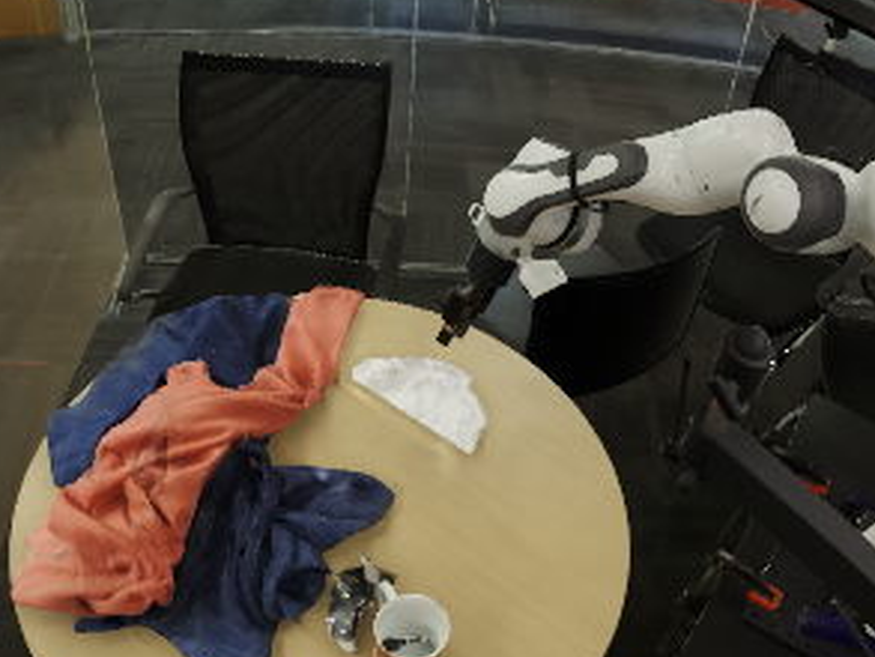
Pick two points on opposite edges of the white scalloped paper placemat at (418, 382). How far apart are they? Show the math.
Physical size ≈ 20.4 cm
Endpoints: (382, 358), (486, 426)
Apparent size = √((486 - 382)² + (426 - 358)²) = 124 px
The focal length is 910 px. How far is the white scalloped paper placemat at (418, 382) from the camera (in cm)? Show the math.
Depth = focal length · physical size / apparent size = 910 · 20.4 / 124 = 149.7 cm
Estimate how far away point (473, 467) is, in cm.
135.4
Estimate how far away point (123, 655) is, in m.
1.142
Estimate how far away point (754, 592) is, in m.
1.014
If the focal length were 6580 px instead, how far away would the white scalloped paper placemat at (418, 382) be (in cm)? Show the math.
Depth = focal length · physical size / apparent size = 6580 · 20.4 / 124 = 1082.5 cm
